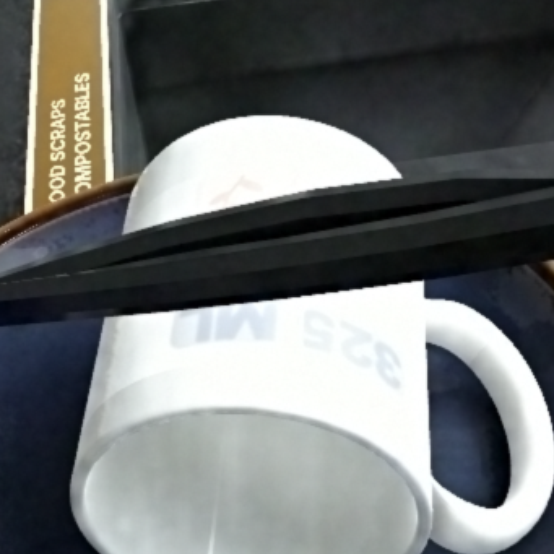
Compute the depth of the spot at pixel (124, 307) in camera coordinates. Around 8.5 cm.
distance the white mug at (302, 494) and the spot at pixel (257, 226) They're about 23.9 cm apart.
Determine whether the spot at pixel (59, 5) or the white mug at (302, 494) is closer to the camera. Closer: the white mug at (302, 494)
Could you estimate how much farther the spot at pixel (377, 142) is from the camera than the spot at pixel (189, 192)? About 32.7 cm further away.
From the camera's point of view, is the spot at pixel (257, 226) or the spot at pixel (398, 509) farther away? The spot at pixel (398, 509) is further.
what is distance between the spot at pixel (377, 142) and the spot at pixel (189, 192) Just about 33.9 cm.
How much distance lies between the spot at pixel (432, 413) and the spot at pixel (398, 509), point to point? Looks like 5.6 cm.
